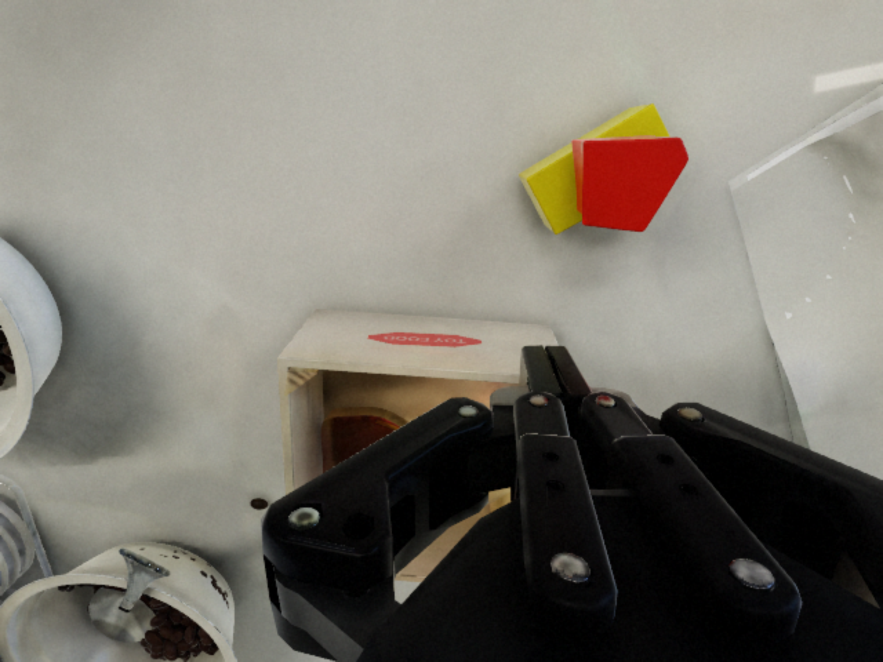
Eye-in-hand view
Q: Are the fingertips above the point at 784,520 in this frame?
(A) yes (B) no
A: A
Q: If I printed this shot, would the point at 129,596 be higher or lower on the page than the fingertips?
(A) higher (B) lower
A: B
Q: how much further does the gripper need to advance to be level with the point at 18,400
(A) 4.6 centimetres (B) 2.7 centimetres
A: A
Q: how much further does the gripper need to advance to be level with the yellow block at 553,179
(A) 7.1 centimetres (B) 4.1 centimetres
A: A
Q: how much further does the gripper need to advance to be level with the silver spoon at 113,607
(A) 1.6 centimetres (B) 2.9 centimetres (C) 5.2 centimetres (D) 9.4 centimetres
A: D
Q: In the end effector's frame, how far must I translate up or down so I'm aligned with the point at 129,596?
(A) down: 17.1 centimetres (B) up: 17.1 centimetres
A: A
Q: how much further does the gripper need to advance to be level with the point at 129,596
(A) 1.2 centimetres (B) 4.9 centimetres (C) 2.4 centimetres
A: B
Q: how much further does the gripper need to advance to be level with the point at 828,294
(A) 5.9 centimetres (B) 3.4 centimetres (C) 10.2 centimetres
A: C
